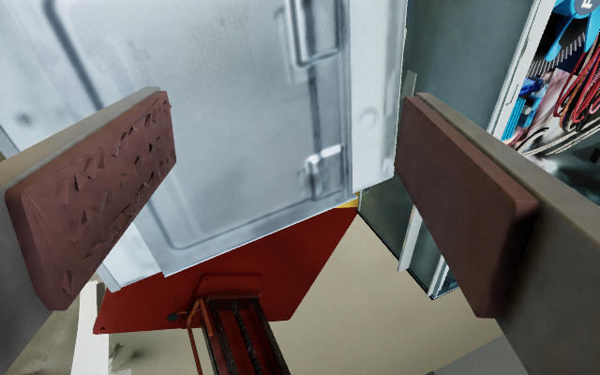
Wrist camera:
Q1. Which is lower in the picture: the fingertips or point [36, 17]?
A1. the fingertips

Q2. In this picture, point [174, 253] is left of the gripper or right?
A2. left

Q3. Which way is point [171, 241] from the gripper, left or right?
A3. left

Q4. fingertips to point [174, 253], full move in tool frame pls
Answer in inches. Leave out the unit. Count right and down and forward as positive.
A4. [-2.4, 3.4, 2.3]

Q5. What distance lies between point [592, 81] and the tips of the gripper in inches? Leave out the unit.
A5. 10.1

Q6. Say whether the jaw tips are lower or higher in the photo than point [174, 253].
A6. higher

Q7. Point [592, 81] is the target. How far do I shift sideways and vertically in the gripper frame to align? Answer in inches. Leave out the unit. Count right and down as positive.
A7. [7.8, 0.8]

